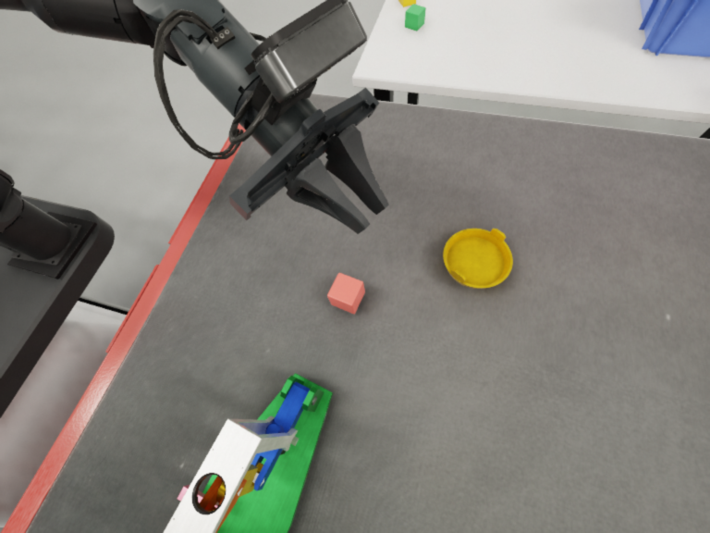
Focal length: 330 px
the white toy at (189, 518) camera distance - 23.3 cm.
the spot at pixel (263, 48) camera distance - 18.9 cm.
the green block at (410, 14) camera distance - 76.7 cm.
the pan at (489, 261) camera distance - 43.7 cm.
